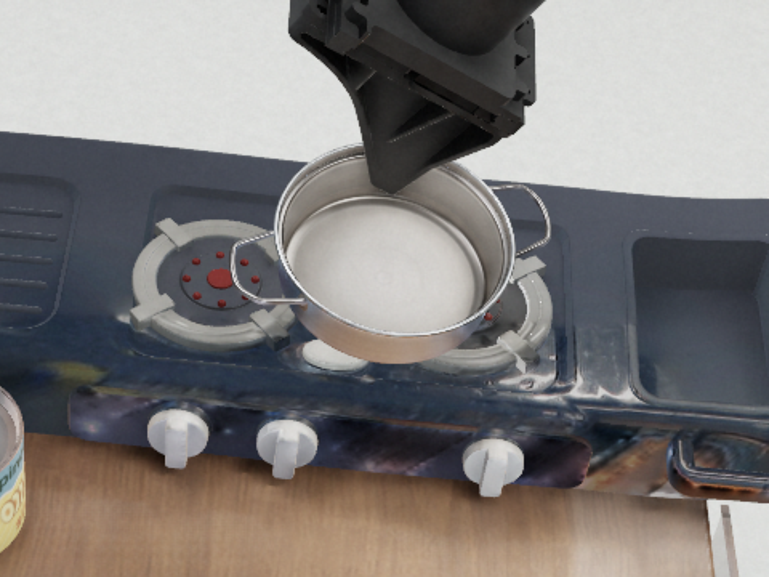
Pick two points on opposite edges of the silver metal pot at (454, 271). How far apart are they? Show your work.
Real size ≈ 10.2 cm
Opposite edges: (299, 170), (480, 320)
Size in the image = sqrt((480 - 299)^2 + (320 - 170)^2) = 235 px
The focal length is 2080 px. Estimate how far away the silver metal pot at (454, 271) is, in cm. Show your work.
Distance = focal length * real size / size in the image = 2080 * 10.2 / 235 = 90.3 cm
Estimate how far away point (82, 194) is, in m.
0.99
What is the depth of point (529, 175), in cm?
212.3
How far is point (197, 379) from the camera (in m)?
0.91
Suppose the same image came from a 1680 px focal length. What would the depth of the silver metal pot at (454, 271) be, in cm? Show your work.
Distance = focal length * real size / size in the image = 1680 * 10.2 / 235 = 72.9 cm
